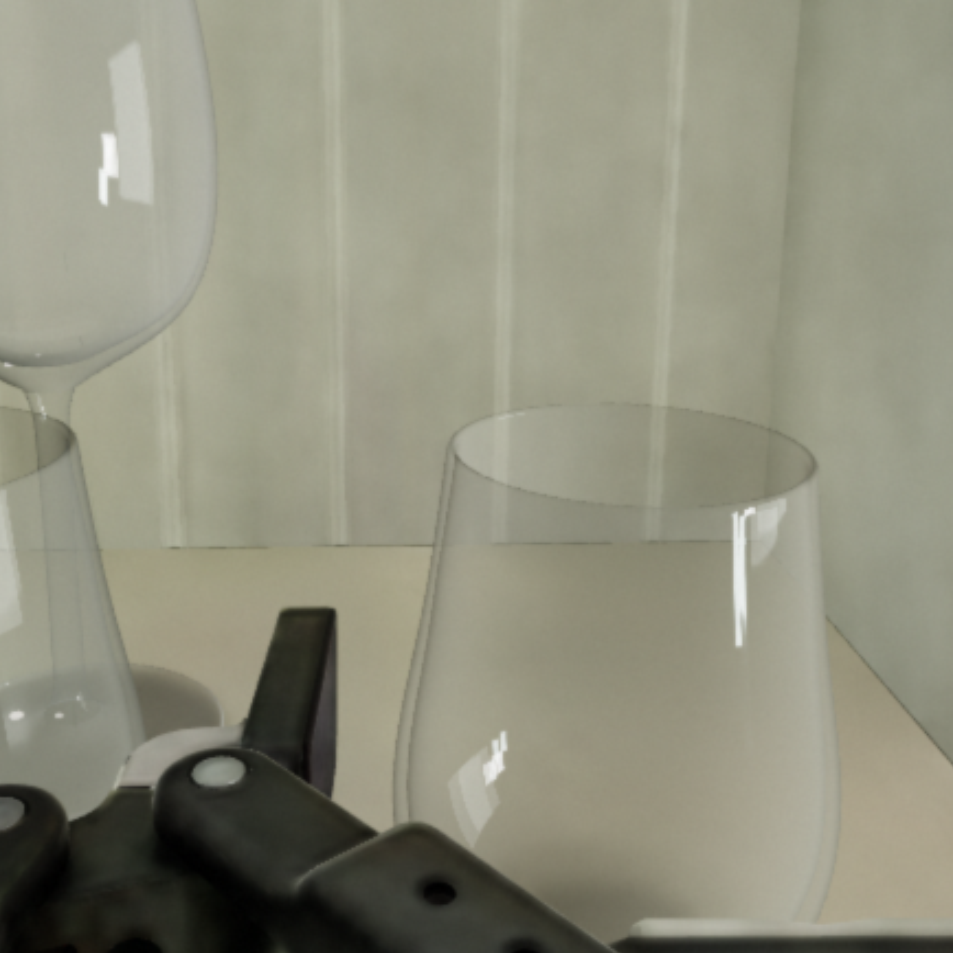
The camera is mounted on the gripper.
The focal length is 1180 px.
sideways and vertical correction to aim the gripper at the clear wine glass at (25, 233)?
Answer: That's 0.116m left and 0.046m up.
Should you shift left or right to be lined up with point (875, 282)?
Answer: Hmm, right.
How much should the hand move up or down, in its own frame, to line up with point (875, 282)?
Answer: Move 0.018m up.
Along the gripper's pointing direction, would the clear wine glass at (25, 233) lie beyond a 0.08m advance? Reply YES or NO.
Answer: YES.
How far must the end effector move forward until its tips are level with point (875, 282)?
Answer: Point (875, 282) is 0.214m ahead.
